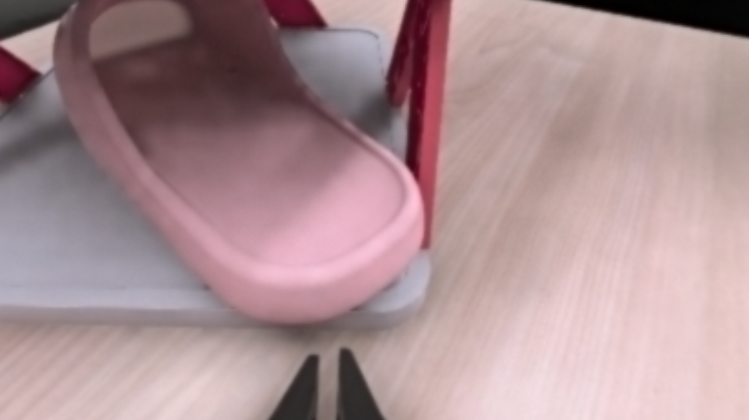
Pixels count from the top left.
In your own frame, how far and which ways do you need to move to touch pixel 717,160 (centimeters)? I'd say 20.8 cm to the right, 2.5 cm up and 13.6 cm forward.
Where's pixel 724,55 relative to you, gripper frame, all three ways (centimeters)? 29.0 cm to the right, 7.1 cm up and 25.9 cm forward.
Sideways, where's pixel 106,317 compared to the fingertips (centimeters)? Around 8.5 cm to the left.
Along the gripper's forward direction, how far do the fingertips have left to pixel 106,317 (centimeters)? Close to 2.7 cm.
